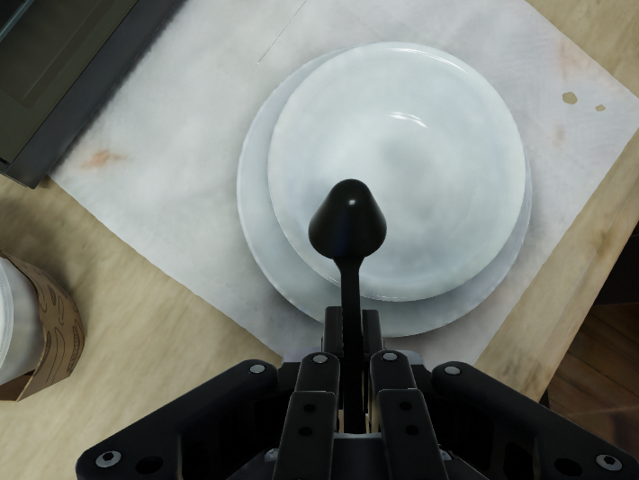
### If I'm looking through this camera, how far away is the brown coffee sleeve at 71,346?
approximately 29.4 centimetres

### depth check: the spot at pixel 574,103 vs the spot at pixel 382,276, which is farther
the spot at pixel 574,103

### How far into the scene is the spot at pixel 75,166, counting from the camera?
approximately 33.1 centimetres

### checking depth order, the spot at pixel 541,92 or the spot at pixel 625,372 nearer the camera?
the spot at pixel 541,92

### Judging by depth only, is the spot at pixel 115,441 nearer to the viewer than the spot at pixel 523,346? (yes/no)
yes

### how far is the spot at pixel 574,103 from the brown coffee sleeve at 71,346 in real life
approximately 33.7 centimetres

